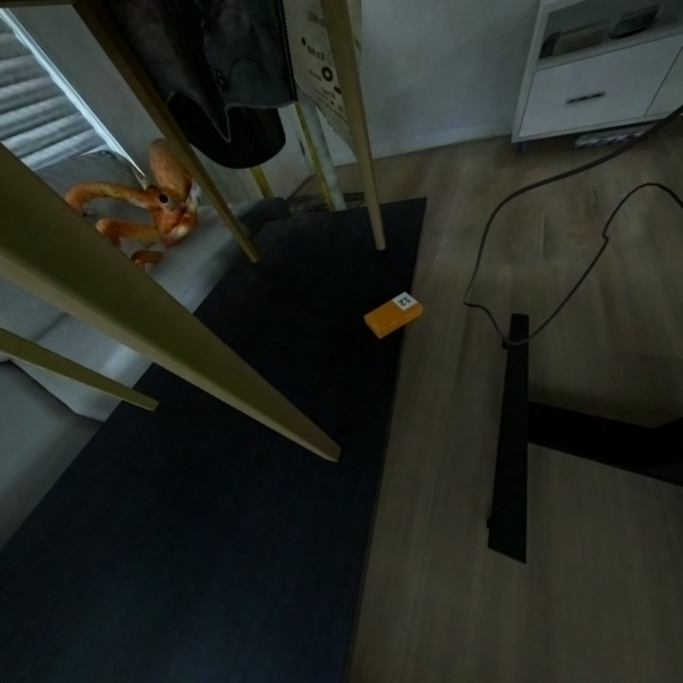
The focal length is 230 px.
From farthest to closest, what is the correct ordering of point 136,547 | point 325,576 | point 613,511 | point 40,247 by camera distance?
point 613,511
point 136,547
point 325,576
point 40,247

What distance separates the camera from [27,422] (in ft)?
1.910

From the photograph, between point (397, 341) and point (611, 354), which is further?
point (611, 354)

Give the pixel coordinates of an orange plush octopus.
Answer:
(179, 205)

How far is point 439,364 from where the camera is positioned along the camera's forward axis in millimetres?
808

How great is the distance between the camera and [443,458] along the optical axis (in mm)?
644

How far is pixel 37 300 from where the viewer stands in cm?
83.5

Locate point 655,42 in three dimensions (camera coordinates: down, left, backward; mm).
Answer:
(-1261, -1326, -987)

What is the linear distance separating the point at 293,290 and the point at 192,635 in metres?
0.576

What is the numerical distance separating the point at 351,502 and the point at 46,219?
1.138 ft

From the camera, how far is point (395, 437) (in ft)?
2.324

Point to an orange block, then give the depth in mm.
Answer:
(392, 319), 425 mm

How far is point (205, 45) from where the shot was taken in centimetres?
43.9

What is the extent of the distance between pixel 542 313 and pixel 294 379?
0.891 m

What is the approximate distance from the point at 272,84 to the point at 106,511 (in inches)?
33.26

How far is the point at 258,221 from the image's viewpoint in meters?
0.962

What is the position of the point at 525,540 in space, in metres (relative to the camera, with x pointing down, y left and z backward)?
(0.368, -0.341, -0.432)

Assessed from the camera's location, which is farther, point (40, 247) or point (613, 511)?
point (613, 511)

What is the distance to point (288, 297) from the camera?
59.0 centimetres
